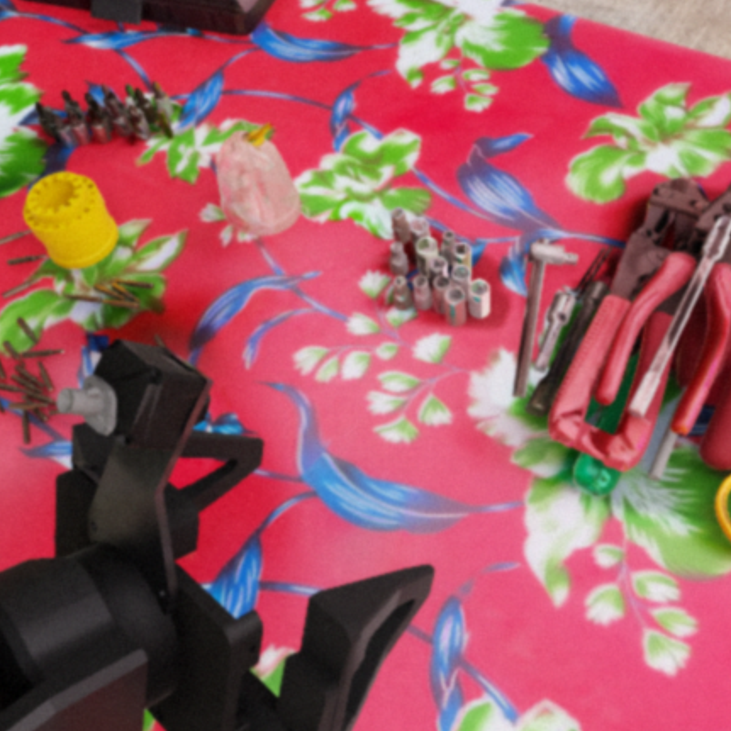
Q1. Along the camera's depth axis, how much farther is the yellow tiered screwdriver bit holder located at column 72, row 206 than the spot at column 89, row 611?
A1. ~30.2 cm.

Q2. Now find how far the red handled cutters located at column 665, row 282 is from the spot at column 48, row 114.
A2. ~46.1 cm.

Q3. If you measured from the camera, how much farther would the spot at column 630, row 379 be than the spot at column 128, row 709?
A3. ~21.8 cm.

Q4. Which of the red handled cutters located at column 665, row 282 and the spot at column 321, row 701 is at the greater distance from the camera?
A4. The red handled cutters located at column 665, row 282.

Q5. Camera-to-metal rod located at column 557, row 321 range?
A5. ~53.7 cm.

